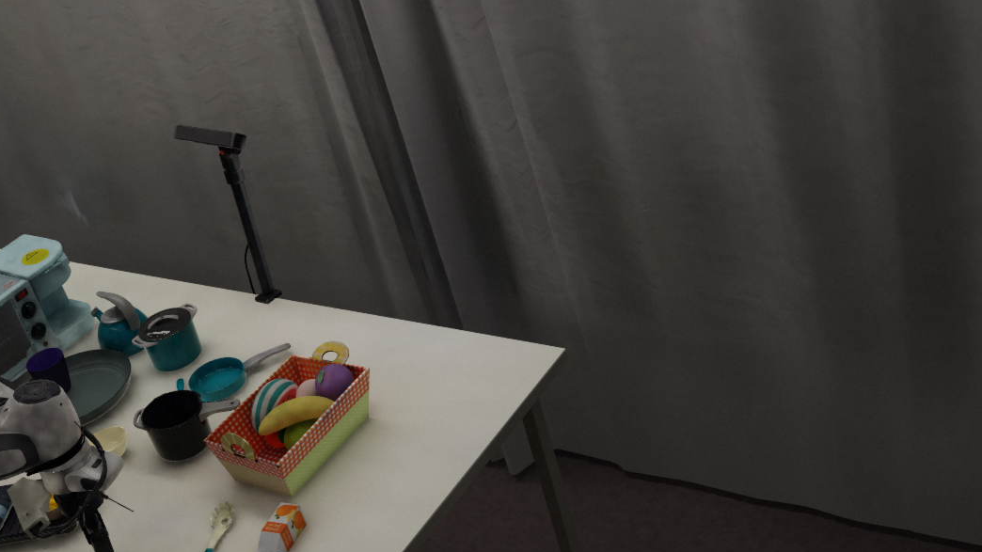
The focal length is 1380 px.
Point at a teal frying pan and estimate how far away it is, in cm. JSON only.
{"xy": [218, 376], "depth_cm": 273.3}
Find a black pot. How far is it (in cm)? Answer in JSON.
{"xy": [172, 420], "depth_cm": 259.5}
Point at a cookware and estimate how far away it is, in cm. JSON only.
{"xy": [148, 329], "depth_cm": 279.7}
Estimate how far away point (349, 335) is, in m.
2.737
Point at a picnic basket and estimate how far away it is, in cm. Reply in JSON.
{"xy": [283, 467], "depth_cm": 228.8}
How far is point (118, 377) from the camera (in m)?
2.826
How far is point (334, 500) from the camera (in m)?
2.305
